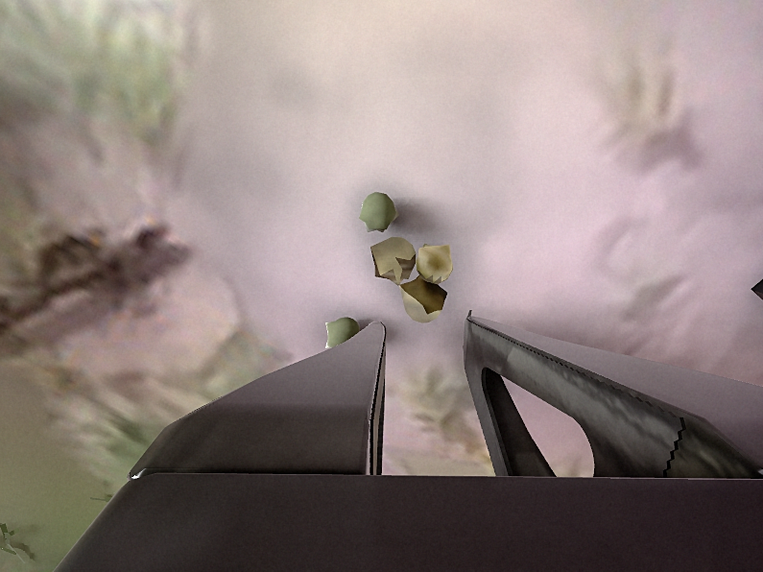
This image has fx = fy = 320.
<question>Measured only along the gripper's pointing direction, how far away from the fingertips is the green seed pod at pixel column 384, row 213? In centimetres, please.</question>
<answer>The along-axis distance from the fingertips to the green seed pod at pixel column 384, row 213 works out to 0.6 centimeters.</answer>
<question>Measured only along the gripper's pointing direction, how far away from the fingertips is the seed pod at pixel column 424, row 296? In centimetres, please.</question>
<answer>The along-axis distance from the fingertips to the seed pod at pixel column 424, row 296 works out to 0.5 centimeters.</answer>
<question>Measured only along the gripper's pointing direction, how far away from the fingertips is the point at column 478, row 38? In centimetres, please.</question>
<answer>The along-axis distance from the fingertips to the point at column 478, row 38 works out to 1.8 centimeters.</answer>
<question>Measured only along the gripper's pointing direction, how far away from the fingertips is the point at column 619, row 34? In centimetres, please.</question>
<answer>The along-axis distance from the fingertips to the point at column 619, row 34 works out to 1.8 centimeters.</answer>
